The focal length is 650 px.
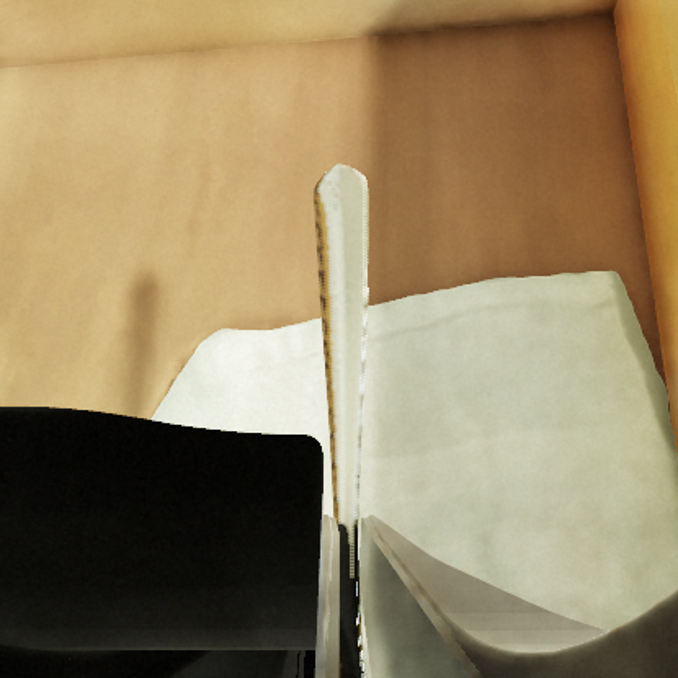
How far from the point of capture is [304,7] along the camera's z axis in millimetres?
305

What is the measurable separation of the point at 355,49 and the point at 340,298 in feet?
0.71

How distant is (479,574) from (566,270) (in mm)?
122

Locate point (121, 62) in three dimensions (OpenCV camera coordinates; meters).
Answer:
(-0.114, -0.144, 0.336)

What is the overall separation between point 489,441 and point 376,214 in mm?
108

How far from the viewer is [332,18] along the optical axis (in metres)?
0.31

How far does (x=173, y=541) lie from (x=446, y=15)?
331 millimetres

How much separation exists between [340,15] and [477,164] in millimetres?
100

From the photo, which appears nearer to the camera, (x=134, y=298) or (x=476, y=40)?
(x=134, y=298)

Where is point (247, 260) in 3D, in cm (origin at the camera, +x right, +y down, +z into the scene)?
(-4.0, -3.4, 28.5)

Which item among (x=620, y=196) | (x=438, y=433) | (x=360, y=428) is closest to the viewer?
(x=360, y=428)

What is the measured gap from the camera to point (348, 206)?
15.4 centimetres

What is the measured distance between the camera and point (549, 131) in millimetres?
288

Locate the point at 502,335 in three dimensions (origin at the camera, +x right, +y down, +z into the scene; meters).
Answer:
(0.063, -0.001, 0.256)

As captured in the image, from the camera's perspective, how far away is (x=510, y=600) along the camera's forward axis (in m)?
0.07

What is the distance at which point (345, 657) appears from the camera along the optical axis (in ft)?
0.39

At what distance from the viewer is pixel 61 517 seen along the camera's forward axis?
2.1 cm

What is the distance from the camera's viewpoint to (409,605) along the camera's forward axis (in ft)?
0.24

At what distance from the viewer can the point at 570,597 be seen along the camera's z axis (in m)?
0.22

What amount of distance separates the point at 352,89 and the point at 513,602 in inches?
11.14

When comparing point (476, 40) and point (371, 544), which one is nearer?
point (371, 544)

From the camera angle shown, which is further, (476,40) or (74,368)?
(476,40)

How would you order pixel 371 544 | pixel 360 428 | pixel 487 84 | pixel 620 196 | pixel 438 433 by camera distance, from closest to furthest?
pixel 371 544 → pixel 360 428 → pixel 438 433 → pixel 620 196 → pixel 487 84
